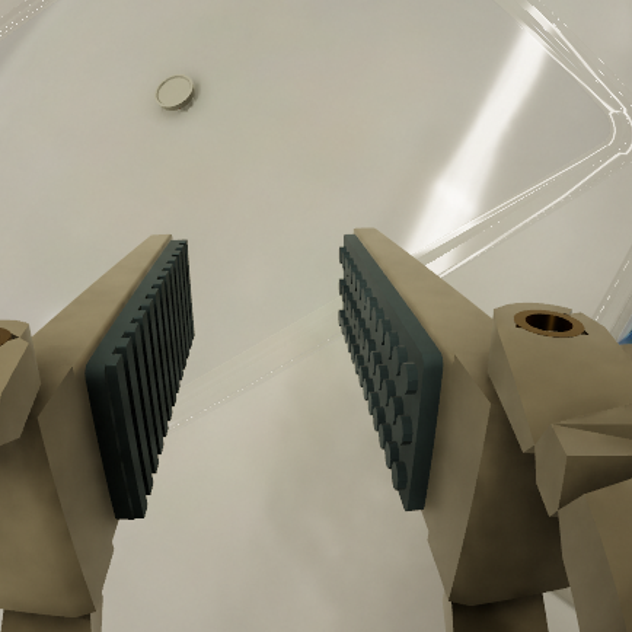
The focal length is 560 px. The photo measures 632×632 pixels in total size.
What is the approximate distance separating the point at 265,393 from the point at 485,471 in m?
0.143

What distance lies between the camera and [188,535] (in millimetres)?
173

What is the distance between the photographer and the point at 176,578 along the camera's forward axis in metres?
0.169

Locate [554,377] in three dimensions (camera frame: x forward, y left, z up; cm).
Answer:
(3.5, -1.6, -0.4)

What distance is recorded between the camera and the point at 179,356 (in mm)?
86

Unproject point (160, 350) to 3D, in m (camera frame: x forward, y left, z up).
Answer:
(0.071, 0.020, -0.005)

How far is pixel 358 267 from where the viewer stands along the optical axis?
0.282ft

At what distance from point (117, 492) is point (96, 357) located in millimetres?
15

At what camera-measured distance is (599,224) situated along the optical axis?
177 millimetres

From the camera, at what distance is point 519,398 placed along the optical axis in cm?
3.4

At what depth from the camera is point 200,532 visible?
0.172m

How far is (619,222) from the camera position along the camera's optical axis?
0.175 metres

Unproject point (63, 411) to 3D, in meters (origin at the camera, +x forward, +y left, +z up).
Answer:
(0.042, 0.021, -0.008)

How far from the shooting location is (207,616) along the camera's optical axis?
164 mm

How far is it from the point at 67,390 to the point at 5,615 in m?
0.025

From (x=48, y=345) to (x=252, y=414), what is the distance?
0.132m
